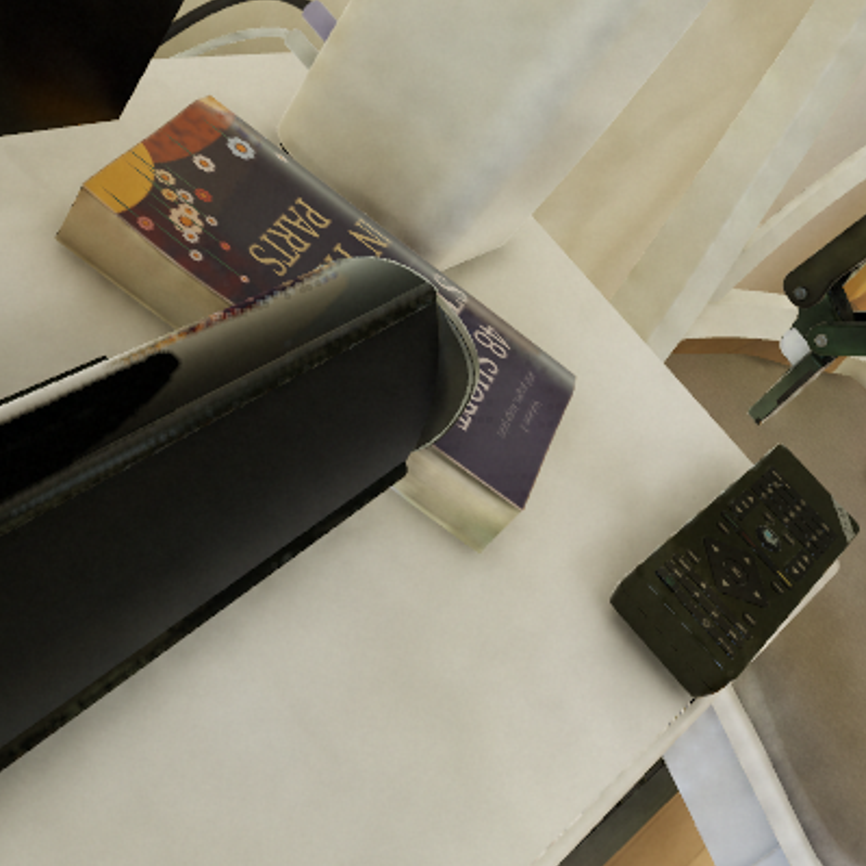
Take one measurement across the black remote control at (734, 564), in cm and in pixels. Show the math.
Actual size ~ 5.4 cm
Opposite edges: (692, 516), (783, 620)
Size in the image = sqrt((783 - 692)**2 + (620 - 516)**2) = 138 px
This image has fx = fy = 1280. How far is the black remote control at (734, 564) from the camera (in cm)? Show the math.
Depth = focal length * actual size / size in the image = 1280 * 5.4 / 138 = 50.1 cm
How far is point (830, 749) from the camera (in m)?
0.768
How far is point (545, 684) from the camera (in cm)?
44.7
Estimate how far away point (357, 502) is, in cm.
40.4
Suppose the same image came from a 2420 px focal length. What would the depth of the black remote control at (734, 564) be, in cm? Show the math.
Depth = focal length * actual size / size in the image = 2420 * 5.4 / 138 = 94.7 cm
